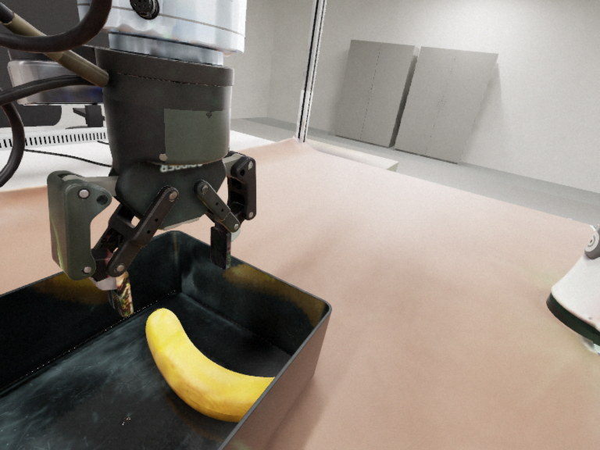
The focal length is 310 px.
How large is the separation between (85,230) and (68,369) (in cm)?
23.2

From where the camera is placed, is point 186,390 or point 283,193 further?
point 283,193

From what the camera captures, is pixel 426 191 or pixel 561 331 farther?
pixel 426 191

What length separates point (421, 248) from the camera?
0.695 m

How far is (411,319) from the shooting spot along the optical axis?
470 millimetres

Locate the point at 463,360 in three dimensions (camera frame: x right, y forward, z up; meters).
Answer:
(0.215, 0.411, -0.178)

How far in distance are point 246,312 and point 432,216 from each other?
67.6 cm

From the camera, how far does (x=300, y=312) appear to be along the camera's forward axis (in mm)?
347

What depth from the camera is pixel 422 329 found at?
1.491 ft

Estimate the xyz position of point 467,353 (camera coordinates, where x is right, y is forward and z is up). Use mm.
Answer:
(226, 423, -174)

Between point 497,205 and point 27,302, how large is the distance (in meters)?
1.224

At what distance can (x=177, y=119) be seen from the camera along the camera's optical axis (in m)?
0.174

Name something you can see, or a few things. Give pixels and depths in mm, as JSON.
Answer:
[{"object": "yellow banana", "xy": [173, 344], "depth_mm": 318}]

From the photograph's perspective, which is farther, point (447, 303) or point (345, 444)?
point (447, 303)

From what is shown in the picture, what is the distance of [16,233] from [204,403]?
0.481 metres

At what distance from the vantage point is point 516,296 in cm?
57.0

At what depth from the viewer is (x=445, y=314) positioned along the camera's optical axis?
49.3 cm

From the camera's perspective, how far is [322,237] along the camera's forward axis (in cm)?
67.5
